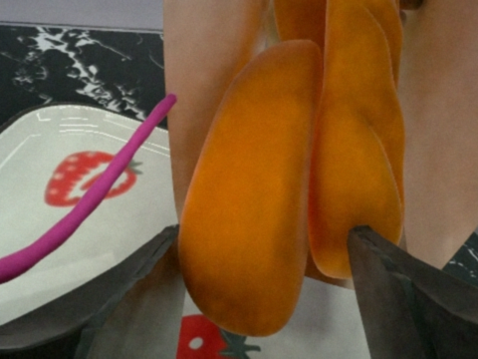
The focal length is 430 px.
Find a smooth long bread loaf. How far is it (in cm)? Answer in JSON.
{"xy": [247, 277], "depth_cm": 10.9}
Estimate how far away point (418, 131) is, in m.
0.250
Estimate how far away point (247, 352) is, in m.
0.211
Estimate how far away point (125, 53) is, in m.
0.429
